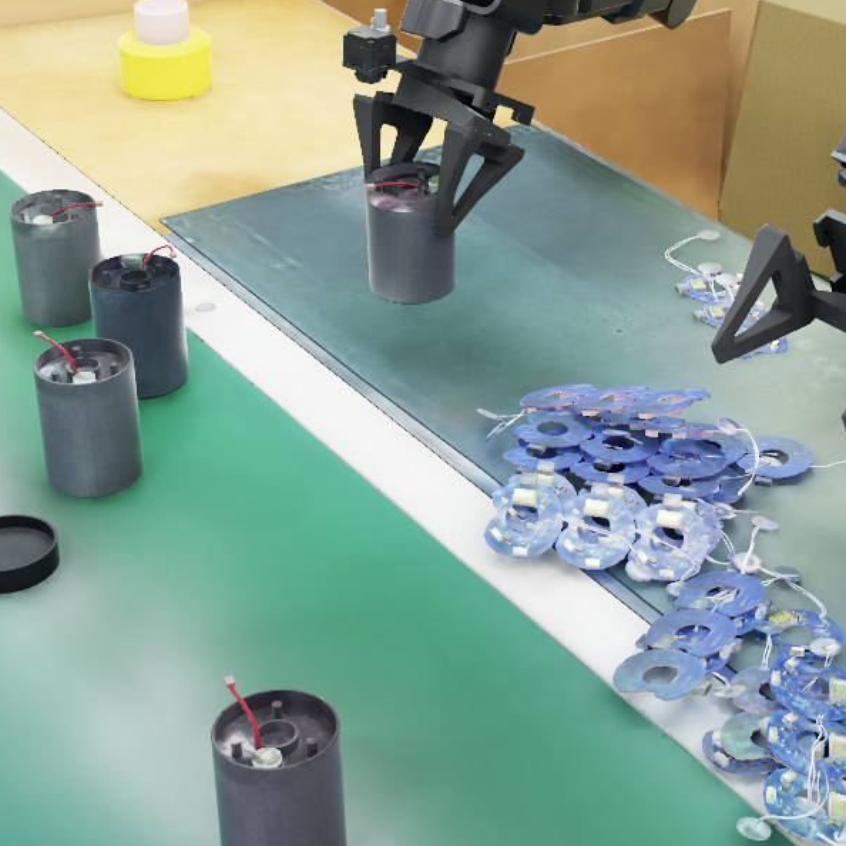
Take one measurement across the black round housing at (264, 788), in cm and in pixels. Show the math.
True size ≈ 5.8 cm
Opposite edges: (215, 791), (342, 784)
Apparent size = sqrt((342 - 215)^2 + (791 - 784)^2) = 127 px
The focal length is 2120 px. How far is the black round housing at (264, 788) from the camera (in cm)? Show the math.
Distance from the camera = focal length * true size / apparent size = 2120 * 5.8 / 127 = 96.8 cm
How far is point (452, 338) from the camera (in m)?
1.47
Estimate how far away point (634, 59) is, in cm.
229.1
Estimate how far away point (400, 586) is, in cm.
121.8
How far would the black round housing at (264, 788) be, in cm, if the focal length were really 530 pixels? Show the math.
Distance from the camera = focal length * true size / apparent size = 530 * 5.8 / 127 = 24.2 cm
